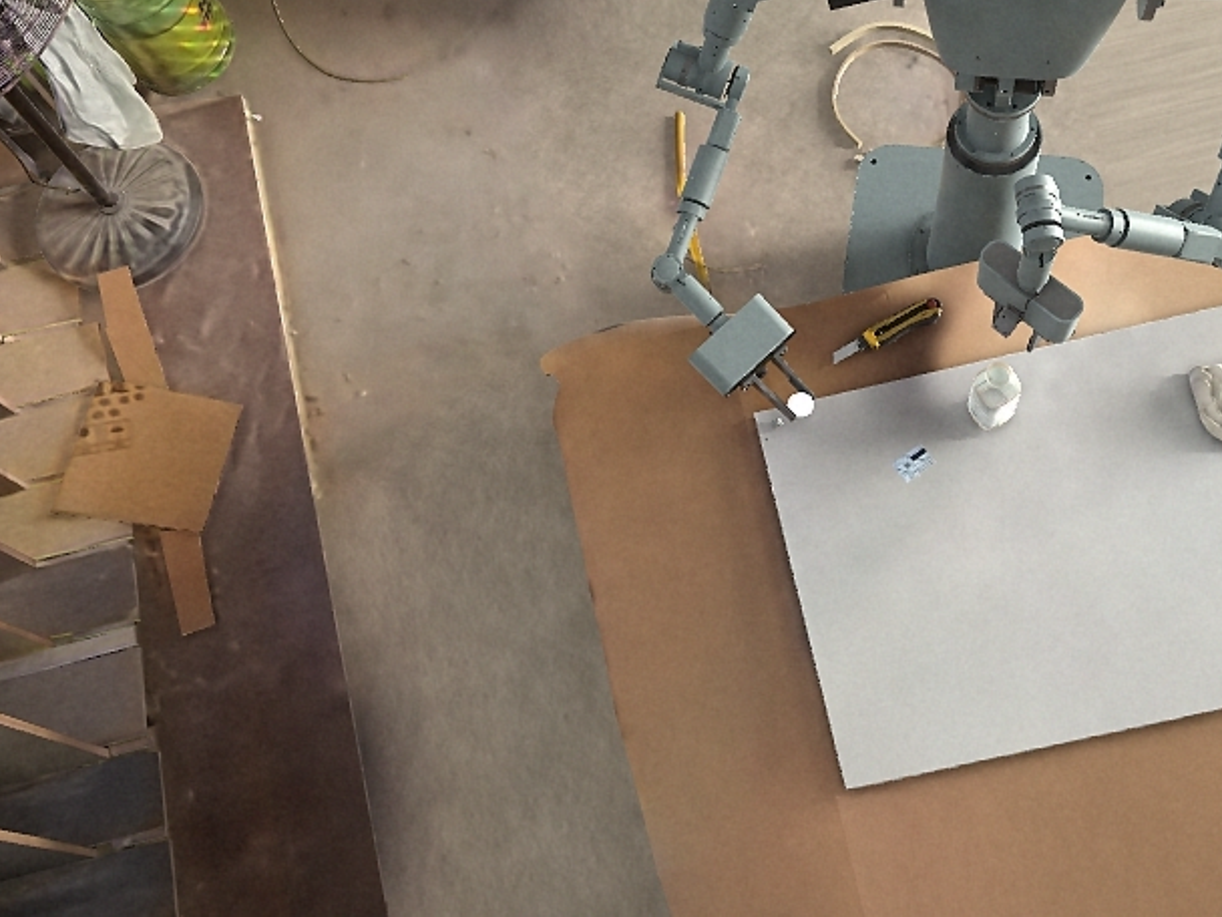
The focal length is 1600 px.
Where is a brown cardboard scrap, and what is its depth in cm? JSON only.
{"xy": [167, 441], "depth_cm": 365.5}
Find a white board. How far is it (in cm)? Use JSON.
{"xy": [1064, 511], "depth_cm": 253.6}
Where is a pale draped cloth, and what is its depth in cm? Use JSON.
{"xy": [113, 121], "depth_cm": 373.8}
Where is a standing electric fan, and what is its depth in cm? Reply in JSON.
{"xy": [161, 210], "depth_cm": 383.9}
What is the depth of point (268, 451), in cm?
363.6
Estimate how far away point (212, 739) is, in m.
3.408
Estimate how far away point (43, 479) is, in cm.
367.0
